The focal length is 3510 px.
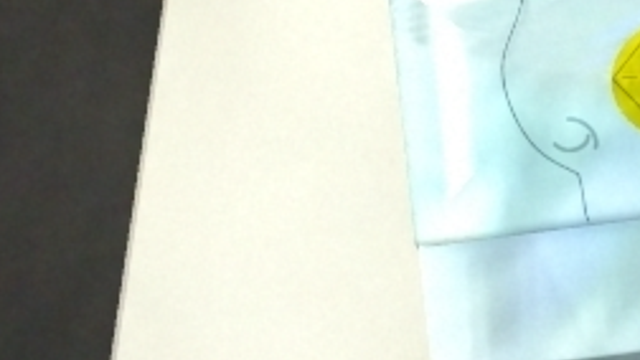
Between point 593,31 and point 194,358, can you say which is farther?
point 194,358

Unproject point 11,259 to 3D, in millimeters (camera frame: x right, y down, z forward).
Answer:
(-241, 62, 2749)

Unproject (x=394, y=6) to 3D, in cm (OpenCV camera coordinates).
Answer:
(3.7, -8.5, 171.2)

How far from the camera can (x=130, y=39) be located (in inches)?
110.60

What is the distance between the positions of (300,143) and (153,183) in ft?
0.273

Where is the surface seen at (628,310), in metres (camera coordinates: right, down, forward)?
(0.144, 0.061, 1.641)

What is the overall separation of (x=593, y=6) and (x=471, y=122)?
0.276 ft

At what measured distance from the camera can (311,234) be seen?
189.7 cm

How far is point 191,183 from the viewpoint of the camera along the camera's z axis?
1917mm

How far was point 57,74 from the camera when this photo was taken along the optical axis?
110.44 inches

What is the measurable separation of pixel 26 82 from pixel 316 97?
2.984 feet

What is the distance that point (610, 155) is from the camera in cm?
166.6

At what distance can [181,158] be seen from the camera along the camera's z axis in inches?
75.72

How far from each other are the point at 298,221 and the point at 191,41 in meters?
0.126

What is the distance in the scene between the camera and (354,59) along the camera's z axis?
193.3 centimetres

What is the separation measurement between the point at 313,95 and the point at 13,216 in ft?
2.857

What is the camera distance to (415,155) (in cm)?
168.0

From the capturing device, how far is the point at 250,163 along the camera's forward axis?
1917 millimetres

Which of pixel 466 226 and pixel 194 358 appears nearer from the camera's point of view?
pixel 466 226

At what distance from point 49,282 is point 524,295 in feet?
3.706
